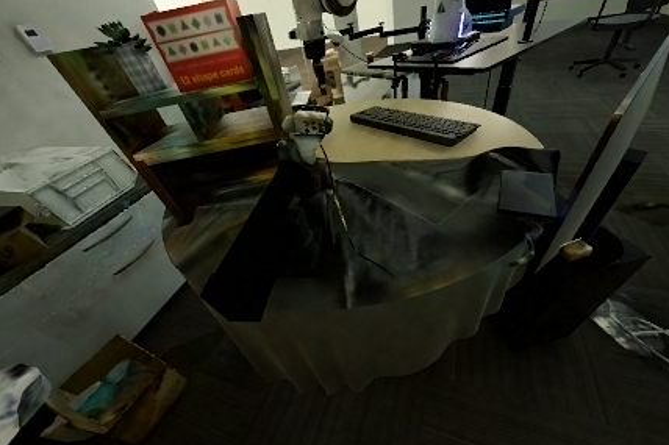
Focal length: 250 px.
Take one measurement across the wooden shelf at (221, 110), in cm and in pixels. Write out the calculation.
True size ~ 33.3 cm
Edges: (114, 140), (287, 92)
Size in the image = sqrt((287 - 114)**2 + (140 - 92)**2) = 180 px
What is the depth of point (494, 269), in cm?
42.6
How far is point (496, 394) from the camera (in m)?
0.883
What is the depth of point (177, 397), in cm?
103.5
